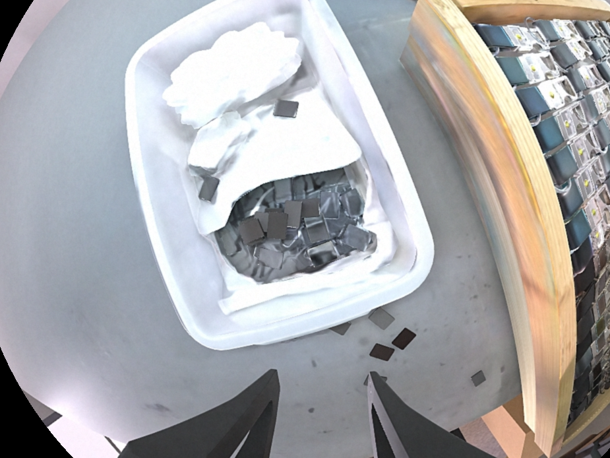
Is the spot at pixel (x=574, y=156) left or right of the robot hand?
right

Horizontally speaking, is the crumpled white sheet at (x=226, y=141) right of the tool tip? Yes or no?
no

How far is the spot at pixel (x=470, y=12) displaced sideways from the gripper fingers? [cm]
right 9 centimeters

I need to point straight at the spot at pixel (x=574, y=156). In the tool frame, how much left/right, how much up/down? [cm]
right 18 centimeters and up 11 centimeters

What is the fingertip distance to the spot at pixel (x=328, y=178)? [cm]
13 centimeters

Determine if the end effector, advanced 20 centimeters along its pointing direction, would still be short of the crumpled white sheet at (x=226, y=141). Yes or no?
no

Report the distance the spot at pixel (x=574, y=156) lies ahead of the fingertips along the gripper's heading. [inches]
2 inches

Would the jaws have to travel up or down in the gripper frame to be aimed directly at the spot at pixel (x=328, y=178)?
up

